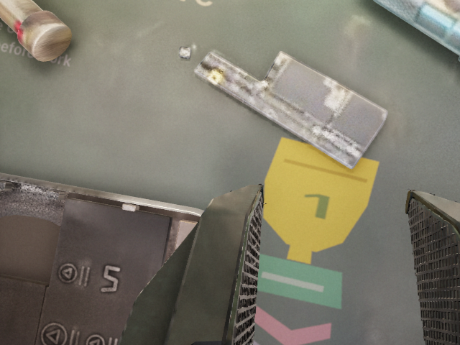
So is the brown screwdriver located at (28, 15) left of the fingers, or right of them?
A. right B. left

B. left

Give me the depth of the phone logic board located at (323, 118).
A. 0.09 m B. 0.17 m C. 0.04 m D. 0.02 m

B. 0.17 m

Left or right: which way must the jaws travel to line up with point (410, 141)?
A. left B. right

B. right

Would you say the end effector should go up or down, in its camera view, to point directly at the brown screwdriver located at (28, 15)?
A. down B. up

B. up

My camera shows point (326, 203); should I move up or down in this frame to point straight at it?
A. up B. down

B. down

Advance the TCP 0.04 m along its approach direction: would it remain short of the brown screwdriver located at (28, 15)?
A. No B. Yes

B. Yes

Going 0.1 m along the direction the fingers point: short of point (326, 203) still?
A. Yes B. No

B. No

How far forward along the gripper's axis does point (410, 141) sit relative to the gripper's fingertips?
A. 0.07 m B. 0.03 m

A. 0.07 m

